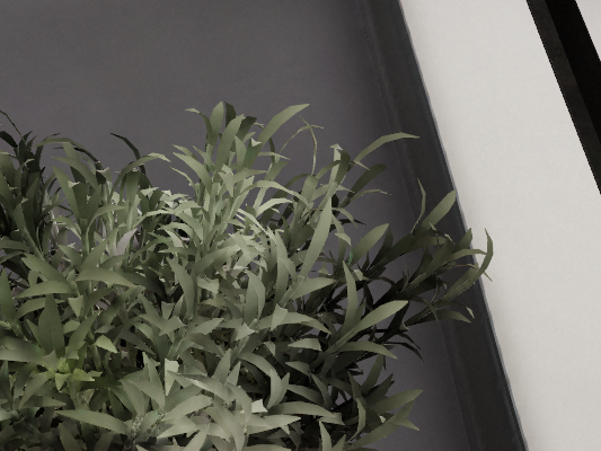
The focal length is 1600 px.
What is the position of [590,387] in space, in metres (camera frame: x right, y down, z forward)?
(0.093, 0.052, 0.518)

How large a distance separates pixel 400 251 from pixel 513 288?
175 mm

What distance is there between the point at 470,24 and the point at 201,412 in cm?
35.8

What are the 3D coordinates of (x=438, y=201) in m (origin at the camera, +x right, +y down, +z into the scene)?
(0.048, -0.008, 0.560)

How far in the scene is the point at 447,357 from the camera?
522 mm

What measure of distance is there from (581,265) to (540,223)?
25 millimetres

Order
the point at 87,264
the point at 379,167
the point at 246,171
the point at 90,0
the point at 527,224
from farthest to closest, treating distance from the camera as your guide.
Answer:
1. the point at 90,0
2. the point at 527,224
3. the point at 379,167
4. the point at 246,171
5. the point at 87,264

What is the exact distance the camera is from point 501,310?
543 mm

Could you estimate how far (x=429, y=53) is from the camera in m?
0.653

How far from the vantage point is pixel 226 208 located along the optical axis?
0.366 meters

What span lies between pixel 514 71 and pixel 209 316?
287 millimetres

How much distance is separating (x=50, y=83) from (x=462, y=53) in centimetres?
16.7

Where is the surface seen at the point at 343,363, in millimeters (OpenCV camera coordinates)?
(10, 32, 369)

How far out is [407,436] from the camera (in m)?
0.496

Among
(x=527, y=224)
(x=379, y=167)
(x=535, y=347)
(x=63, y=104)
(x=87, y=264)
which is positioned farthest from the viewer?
(x=63, y=104)

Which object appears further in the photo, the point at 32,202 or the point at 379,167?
the point at 379,167

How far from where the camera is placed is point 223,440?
1.157 ft

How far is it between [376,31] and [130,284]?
0.353 m

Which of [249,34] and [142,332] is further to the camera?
[249,34]

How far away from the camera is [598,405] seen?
1.679ft

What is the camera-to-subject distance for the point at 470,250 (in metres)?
0.378

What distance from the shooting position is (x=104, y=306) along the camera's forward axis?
40.3cm

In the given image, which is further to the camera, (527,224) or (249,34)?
(249,34)
